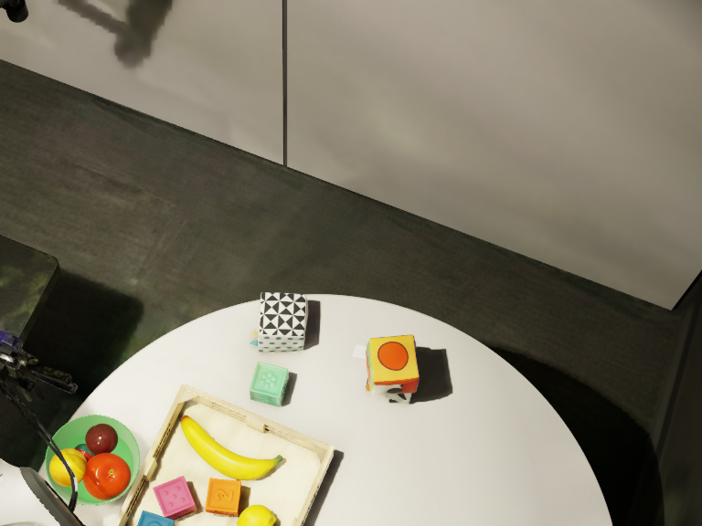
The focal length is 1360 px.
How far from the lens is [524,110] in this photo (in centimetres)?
268.4

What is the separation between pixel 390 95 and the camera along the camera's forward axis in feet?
9.279

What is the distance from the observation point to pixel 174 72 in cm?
311.0

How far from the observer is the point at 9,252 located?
2372mm

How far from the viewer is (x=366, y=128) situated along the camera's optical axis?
2.996 meters

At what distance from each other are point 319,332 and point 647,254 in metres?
0.966

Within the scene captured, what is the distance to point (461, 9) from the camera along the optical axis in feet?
8.062

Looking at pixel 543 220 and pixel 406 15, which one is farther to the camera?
pixel 543 220

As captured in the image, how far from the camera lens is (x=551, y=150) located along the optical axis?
2779 millimetres

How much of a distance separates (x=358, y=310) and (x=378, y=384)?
0.758 ft

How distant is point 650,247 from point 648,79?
643mm

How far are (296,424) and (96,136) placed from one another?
50.69 inches

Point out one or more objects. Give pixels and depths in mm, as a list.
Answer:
- dark fruit (97, 445): 2219 mm
- pink block (173, 507): 2210 mm
- red fruit (116, 478): 2200 mm
- yellow banana (248, 468): 2256 mm
- green block (266, 381): 2298 mm
- patterned block (282, 317): 2313 mm

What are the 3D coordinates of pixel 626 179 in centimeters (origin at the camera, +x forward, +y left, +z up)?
(277.0, -56.3, 17.1)

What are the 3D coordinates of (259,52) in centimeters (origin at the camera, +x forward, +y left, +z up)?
(287.7, 19.5, 44.7)

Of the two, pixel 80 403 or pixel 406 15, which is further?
pixel 80 403

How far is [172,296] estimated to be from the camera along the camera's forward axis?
3.193 meters
